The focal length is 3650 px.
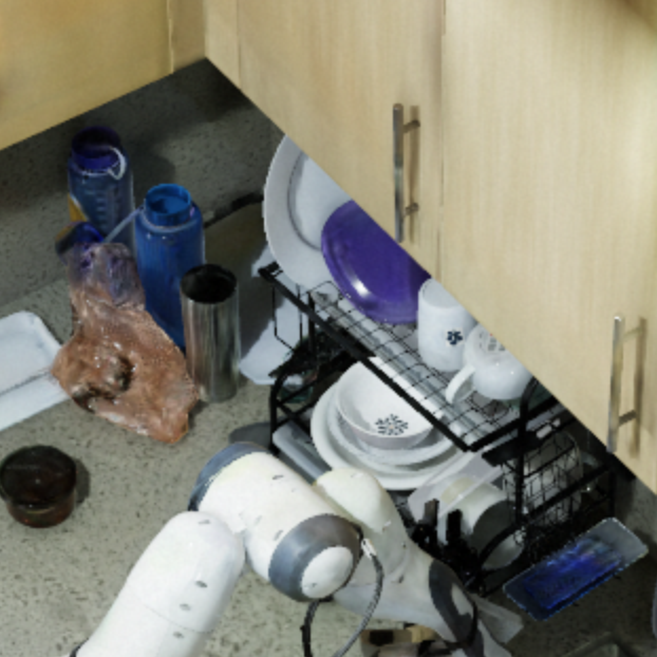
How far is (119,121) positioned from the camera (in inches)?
193.86

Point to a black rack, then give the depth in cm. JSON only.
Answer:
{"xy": [398, 347], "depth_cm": 457.6}

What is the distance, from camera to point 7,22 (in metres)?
4.255

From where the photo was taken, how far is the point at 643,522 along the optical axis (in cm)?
465.2

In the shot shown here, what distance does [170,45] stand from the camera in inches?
174.72

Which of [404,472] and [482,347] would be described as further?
[404,472]

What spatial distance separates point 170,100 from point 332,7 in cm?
85.2

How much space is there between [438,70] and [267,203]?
0.550m

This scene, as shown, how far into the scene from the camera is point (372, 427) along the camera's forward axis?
15.523 feet

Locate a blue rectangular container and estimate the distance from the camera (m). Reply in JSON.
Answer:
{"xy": [562, 584], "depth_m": 4.534}

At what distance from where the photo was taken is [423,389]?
14.771ft

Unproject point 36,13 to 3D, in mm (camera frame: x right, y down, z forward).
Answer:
(-341, -368, 4275)

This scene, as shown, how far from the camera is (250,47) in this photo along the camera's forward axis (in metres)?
4.369

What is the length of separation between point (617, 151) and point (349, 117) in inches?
22.55

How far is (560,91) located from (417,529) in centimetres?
83.7

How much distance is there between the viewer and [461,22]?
3.887m

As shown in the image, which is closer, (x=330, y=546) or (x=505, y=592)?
(x=330, y=546)

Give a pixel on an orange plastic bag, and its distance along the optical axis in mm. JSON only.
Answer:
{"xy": [108, 296], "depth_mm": 4789}

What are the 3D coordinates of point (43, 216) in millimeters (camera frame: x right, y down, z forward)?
(-387, -152, 4950)

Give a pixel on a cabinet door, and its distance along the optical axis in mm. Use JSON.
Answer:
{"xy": [596, 45], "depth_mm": 3663}
